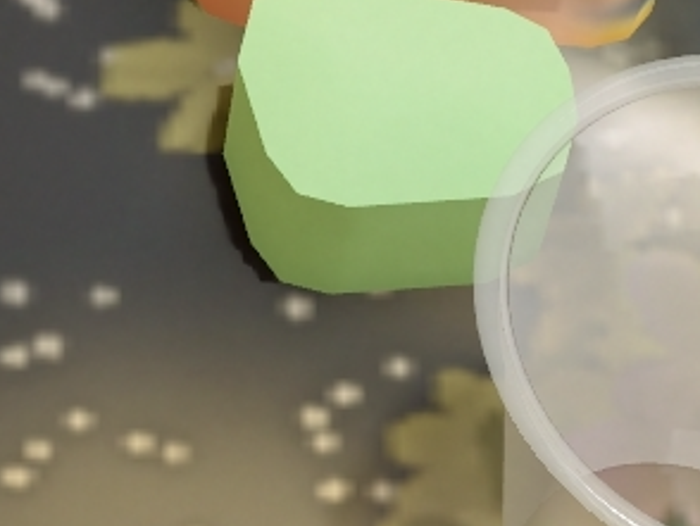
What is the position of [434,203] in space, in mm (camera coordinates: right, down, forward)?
(11, -8, 651)

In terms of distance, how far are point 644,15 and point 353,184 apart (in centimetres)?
6.5

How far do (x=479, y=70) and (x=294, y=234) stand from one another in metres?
0.033

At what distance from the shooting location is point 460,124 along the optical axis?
2.135ft

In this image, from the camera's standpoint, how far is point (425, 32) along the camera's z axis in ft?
2.152

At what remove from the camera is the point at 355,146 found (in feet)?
2.129

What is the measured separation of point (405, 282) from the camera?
67.5 centimetres

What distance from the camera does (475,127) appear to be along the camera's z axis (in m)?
0.651

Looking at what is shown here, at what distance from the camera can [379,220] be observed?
2.146ft

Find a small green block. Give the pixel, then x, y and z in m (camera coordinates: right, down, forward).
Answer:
(391, 174), at (0.005, -0.011, 0.649)

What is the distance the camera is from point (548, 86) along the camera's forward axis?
656 millimetres

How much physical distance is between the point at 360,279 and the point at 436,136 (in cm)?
3.0

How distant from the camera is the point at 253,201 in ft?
2.193

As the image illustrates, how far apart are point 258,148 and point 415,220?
22 millimetres

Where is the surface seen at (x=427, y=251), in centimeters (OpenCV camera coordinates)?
(1.0, -0.2, 66.6)
